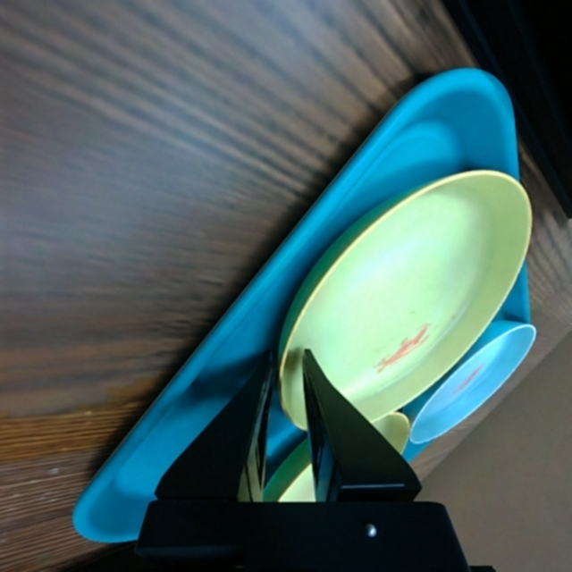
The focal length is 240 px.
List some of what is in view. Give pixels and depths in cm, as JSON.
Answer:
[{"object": "yellow plate", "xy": [477, 226], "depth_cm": 15.1}]

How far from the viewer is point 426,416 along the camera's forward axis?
0.32 m

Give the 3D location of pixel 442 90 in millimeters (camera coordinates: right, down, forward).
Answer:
(54, -68, 82)

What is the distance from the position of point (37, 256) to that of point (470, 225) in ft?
0.69

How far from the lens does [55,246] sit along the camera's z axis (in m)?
0.07

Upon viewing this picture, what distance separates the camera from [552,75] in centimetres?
10.1

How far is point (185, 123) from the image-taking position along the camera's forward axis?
73 mm

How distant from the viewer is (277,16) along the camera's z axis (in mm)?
70

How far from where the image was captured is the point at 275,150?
3.46 inches

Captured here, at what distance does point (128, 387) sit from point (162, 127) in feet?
0.36

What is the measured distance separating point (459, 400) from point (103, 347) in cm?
42.3

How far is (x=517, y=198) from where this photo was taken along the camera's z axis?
0.12 metres

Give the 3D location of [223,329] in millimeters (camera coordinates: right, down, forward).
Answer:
(-25, 17, 94)

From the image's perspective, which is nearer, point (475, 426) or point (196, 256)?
point (196, 256)

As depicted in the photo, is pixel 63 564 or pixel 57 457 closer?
pixel 57 457

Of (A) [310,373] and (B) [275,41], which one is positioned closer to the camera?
(B) [275,41]

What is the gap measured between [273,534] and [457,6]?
0.561ft

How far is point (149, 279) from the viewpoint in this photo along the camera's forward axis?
0.09 metres
